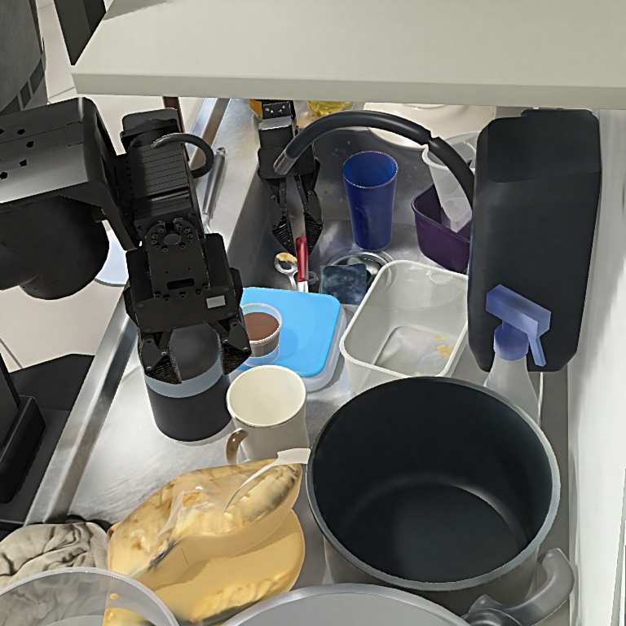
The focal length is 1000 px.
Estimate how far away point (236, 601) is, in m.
0.96
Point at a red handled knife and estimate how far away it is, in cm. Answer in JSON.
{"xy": [300, 244], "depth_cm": 151.6}
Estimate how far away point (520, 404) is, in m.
0.99
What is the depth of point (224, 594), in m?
0.96
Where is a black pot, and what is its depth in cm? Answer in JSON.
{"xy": [409, 459], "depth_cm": 108.3}
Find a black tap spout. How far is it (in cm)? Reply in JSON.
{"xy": [382, 121], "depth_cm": 115.6}
